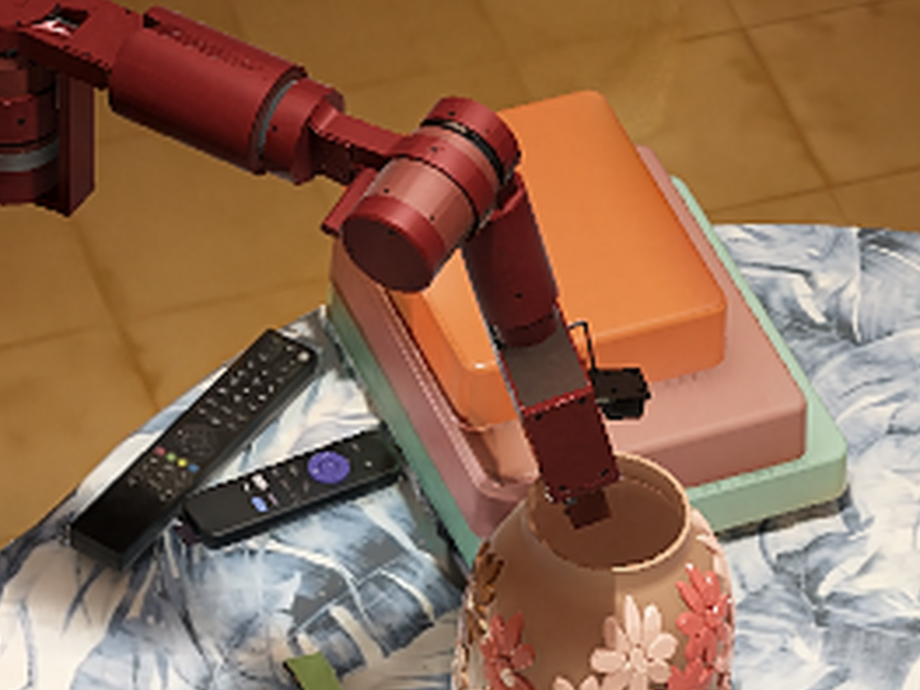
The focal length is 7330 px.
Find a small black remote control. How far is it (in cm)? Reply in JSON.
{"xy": [358, 467], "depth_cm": 454.5}
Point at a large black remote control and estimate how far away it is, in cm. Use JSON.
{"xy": [166, 471], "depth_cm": 453.5}
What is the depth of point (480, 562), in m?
4.333
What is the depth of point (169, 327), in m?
5.713
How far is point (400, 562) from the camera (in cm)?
451.9
